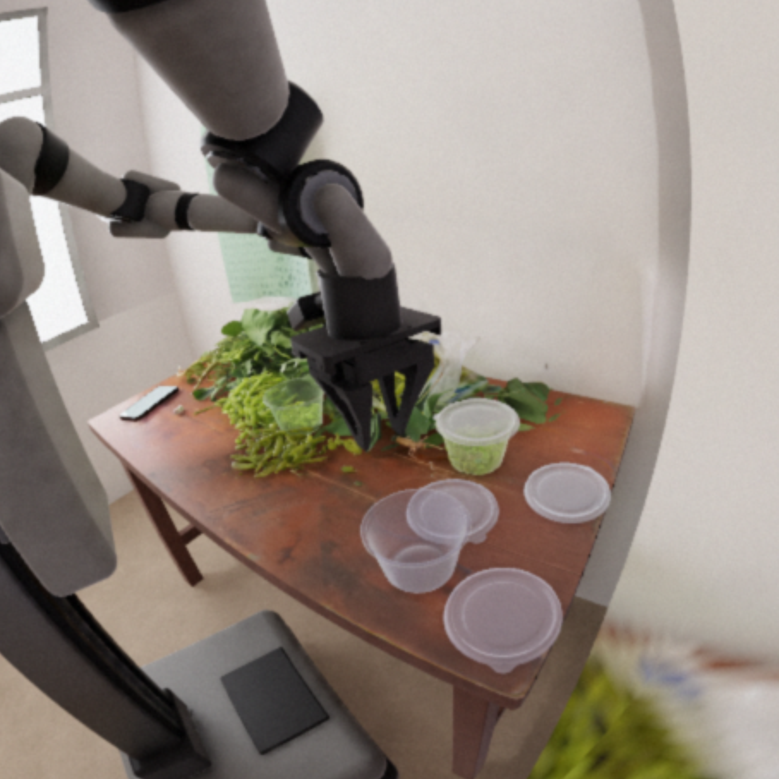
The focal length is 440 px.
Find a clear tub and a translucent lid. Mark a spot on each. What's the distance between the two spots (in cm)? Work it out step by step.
Clear tub: pixel (404, 519), depth: about 50.7 cm
Translucent lid: pixel (549, 493), depth: about 55.5 cm
Gap in the image plane: about 20.0 cm
Depth gap = 55.5 - 50.7 = 4.8 cm
Total distance = sqrt(gap in the image plane^2 + depth gap^2) = sqrt(20.0^2 + 4.8^2) = 20.6 cm
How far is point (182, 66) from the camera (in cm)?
13.1
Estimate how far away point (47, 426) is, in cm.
31.3
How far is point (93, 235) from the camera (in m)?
1.328
